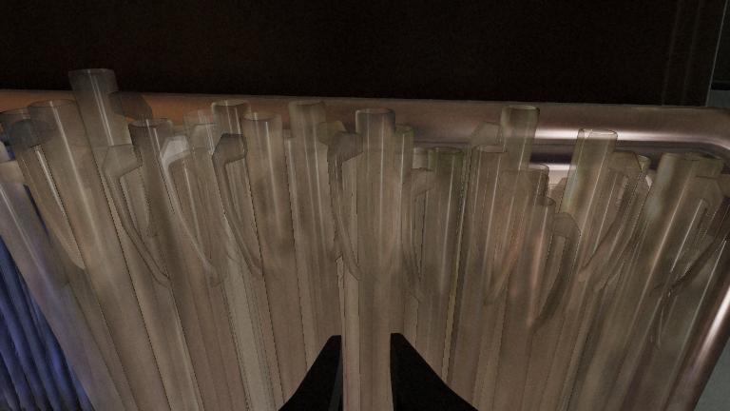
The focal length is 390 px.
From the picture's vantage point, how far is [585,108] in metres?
0.105

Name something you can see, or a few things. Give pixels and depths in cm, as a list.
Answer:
- translucent plastic tube (374,397): 12.1 cm

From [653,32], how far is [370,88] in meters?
0.090

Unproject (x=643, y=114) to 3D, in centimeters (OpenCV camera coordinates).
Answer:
(7.5, -2.5, 10.5)

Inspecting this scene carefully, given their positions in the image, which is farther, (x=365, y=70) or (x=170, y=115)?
(x=365, y=70)

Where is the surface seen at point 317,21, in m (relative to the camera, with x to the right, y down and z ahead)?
(-0.014, -0.055, 0.117)

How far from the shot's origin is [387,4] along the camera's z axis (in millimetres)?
116

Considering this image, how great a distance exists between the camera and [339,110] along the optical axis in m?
0.102

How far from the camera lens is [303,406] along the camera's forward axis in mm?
70

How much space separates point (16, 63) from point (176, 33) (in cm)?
5.0

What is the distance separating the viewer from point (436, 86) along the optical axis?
0.125 meters

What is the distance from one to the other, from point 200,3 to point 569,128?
11.1cm

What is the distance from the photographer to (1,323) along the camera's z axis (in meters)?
0.137

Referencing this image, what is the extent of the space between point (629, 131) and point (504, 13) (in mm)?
50

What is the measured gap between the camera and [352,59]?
0.121m

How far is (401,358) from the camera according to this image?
0.090 meters

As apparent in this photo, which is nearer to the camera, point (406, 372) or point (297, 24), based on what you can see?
point (406, 372)

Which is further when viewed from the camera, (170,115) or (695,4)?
(695,4)
